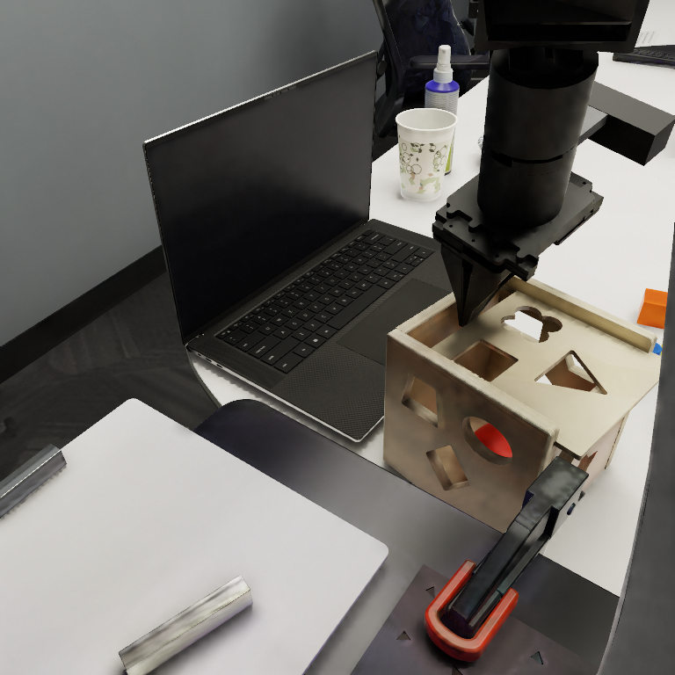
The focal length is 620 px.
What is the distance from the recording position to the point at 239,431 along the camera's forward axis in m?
0.38

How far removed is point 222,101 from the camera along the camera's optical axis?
6.882 feet

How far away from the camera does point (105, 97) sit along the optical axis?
169.8 centimetres

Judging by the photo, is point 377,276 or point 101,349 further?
point 101,349

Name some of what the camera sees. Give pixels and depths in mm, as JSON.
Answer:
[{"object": "patterned paper cup", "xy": [428, 140], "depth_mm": 868}, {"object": "metal bar", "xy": [15, 488], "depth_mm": 329}, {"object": "laptop", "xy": [238, 286], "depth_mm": 699}]

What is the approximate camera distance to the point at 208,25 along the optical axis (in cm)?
193.9

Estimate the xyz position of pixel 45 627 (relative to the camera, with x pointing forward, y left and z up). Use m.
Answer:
(0.281, 0.132, -0.131)

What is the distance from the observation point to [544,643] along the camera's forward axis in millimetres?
269

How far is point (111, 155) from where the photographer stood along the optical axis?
1774mm

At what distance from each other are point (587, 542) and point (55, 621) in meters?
0.38

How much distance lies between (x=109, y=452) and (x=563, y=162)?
317mm

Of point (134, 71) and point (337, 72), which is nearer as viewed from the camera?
point (337, 72)

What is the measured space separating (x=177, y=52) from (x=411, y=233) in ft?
4.54

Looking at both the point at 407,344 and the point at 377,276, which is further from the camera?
the point at 377,276

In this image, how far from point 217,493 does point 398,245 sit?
532 millimetres

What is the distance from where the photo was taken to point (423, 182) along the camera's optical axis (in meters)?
0.91

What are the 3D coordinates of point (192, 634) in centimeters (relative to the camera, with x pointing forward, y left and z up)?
(26.8, 6.3, -12.8)

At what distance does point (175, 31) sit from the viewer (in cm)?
183.5
